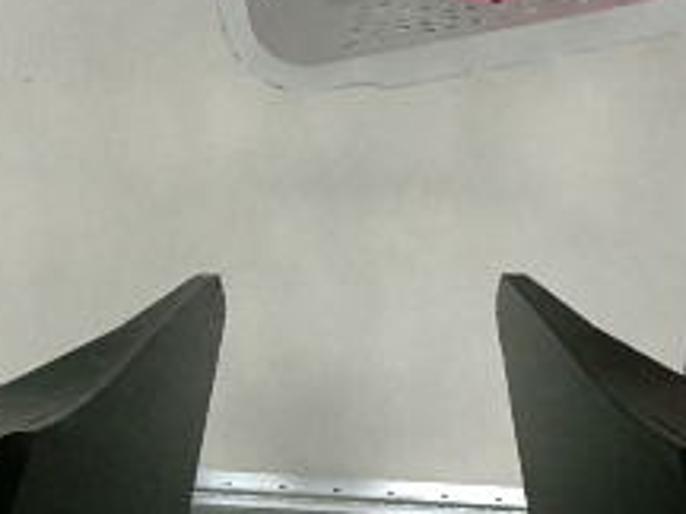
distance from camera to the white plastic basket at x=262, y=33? roughly 32.3 centimeters
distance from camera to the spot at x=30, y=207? roughly 46.2 centimeters
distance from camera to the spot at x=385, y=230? roughly 44.8 centimeters
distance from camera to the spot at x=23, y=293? roughly 47.9 centimeters
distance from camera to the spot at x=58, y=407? roughly 8.3 centimeters
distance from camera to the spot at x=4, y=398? roughly 8.7 centimeters
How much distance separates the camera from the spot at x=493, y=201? roughly 43.8 centimeters
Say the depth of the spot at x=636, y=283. roughly 44.5 centimeters
